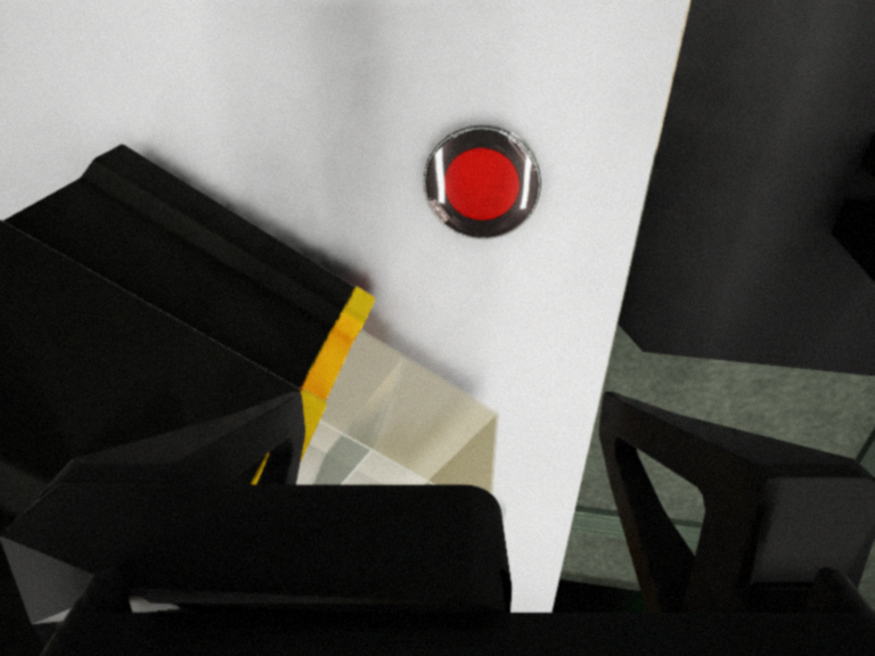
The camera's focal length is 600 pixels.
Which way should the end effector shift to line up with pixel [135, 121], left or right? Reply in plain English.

Going by the photo, left.

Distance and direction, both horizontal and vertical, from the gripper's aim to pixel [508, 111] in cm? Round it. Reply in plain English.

You'd go 3 cm to the right and 7 cm up.

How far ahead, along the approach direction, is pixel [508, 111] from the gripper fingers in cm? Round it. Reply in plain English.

That'd be 17 cm.

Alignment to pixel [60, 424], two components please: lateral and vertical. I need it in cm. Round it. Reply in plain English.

Correction is 13 cm to the left and 2 cm down.

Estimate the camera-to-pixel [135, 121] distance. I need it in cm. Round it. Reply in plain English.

Its depth is about 33 cm.

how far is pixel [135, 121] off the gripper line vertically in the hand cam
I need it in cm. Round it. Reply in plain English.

Go 6 cm up.

